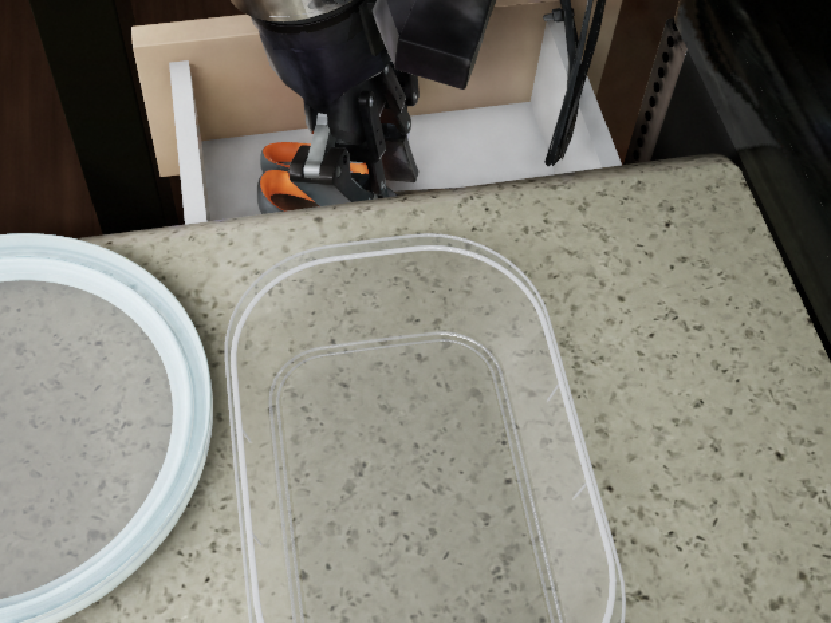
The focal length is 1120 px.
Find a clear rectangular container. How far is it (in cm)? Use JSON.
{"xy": [414, 472], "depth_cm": 47.6}
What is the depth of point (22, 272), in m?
0.532
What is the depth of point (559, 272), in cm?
54.1
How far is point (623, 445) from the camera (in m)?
0.488
